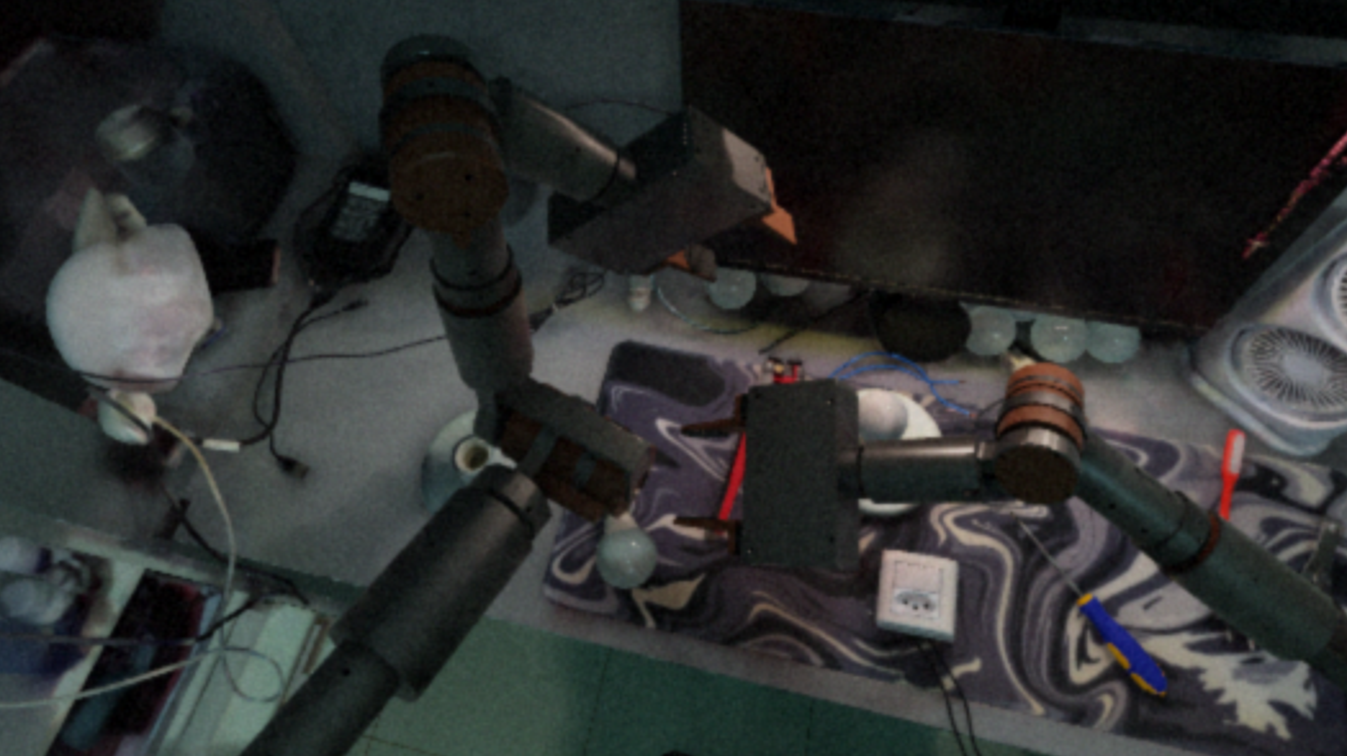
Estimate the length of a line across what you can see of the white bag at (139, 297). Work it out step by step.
Physical size ≈ 15.6 cm
Endpoints: (61, 267), (210, 325)
Apparent size = sqrt((210 - 61)^2 + (325 - 267)^2) = 160 px
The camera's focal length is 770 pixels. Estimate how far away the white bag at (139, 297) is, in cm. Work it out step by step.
Distance = focal length * physical size / apparent size = 770 * 15.6 / 160 = 75.1 cm
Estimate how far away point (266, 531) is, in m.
0.81
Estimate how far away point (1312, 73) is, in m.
0.54
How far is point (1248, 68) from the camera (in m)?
0.54
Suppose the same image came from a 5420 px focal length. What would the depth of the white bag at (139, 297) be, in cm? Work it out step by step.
Distance = focal length * physical size / apparent size = 5420 * 15.6 / 160 = 528.5 cm
